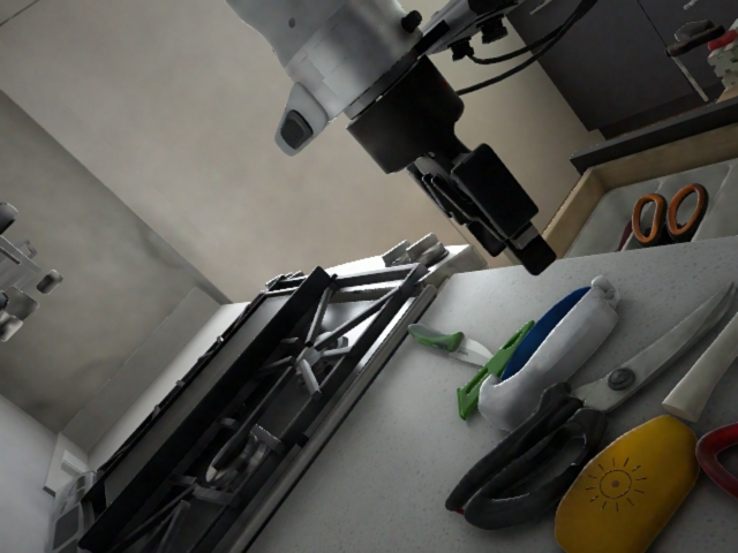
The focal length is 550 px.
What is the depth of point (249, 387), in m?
0.874
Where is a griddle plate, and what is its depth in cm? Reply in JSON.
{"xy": [118, 501], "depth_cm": 77.5}
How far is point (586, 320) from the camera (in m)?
0.423
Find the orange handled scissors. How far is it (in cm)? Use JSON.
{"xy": [661, 235], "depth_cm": 67.2}
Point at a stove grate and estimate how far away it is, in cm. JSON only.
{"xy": [209, 537], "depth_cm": 58.1}
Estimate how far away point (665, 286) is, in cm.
42.5
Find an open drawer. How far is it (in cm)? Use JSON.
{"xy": [674, 148], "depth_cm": 71.8}
